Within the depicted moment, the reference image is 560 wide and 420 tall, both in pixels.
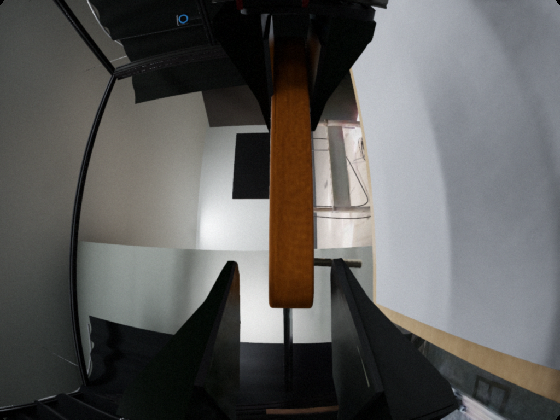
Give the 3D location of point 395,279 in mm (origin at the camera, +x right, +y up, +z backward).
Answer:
(169, -102, -311)

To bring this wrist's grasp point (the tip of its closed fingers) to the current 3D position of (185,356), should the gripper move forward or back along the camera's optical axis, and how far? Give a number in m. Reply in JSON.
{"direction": "back", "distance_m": 0.054}

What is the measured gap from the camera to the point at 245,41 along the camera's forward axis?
0.092 metres

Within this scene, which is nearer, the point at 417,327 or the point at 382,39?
the point at 417,327

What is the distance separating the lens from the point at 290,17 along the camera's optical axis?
1.323 meters

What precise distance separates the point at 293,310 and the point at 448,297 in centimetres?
141.7

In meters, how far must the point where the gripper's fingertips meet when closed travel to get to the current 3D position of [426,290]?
0.208

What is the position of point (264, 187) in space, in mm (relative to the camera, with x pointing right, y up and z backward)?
(-110, 165, -1734)

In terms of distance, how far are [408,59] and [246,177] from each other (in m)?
1.571

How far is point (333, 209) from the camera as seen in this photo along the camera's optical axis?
65.39 inches

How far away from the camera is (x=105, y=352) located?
3.576 ft

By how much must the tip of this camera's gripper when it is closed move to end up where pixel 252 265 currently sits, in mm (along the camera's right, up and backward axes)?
(-188, -335, -1443)

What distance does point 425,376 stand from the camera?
0.166 feet

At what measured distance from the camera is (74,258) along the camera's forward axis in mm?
1059

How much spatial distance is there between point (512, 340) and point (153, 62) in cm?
192.8

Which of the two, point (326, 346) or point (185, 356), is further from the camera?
point (326, 346)

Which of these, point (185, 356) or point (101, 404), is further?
point (101, 404)

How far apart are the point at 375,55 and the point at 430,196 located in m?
0.279

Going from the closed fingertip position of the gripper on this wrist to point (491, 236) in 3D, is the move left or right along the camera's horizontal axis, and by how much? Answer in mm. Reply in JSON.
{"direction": "right", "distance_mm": 164}

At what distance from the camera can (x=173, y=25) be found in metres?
1.234

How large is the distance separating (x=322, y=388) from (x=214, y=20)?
58.17 inches

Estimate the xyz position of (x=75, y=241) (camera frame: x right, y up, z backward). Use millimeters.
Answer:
(-1256, -193, -1078)

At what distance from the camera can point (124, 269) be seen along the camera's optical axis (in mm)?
1543

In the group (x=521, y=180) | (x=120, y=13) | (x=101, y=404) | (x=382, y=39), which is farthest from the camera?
(x=120, y=13)

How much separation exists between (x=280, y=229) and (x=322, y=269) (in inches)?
59.62

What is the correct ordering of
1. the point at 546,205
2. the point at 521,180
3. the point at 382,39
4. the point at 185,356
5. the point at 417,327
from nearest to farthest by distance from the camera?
the point at 185,356
the point at 546,205
the point at 521,180
the point at 417,327
the point at 382,39

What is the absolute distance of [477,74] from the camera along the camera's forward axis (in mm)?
130
